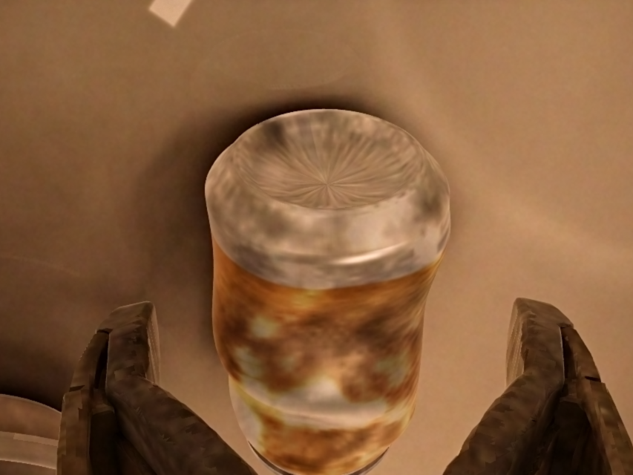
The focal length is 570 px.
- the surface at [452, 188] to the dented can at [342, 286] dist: 0.084 m.
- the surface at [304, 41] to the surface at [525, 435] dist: 0.107 m.
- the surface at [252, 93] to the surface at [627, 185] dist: 0.147 m.
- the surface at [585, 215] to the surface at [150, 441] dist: 0.179 m.
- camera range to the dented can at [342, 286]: 0.124 m.
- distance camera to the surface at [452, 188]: 0.193 m.
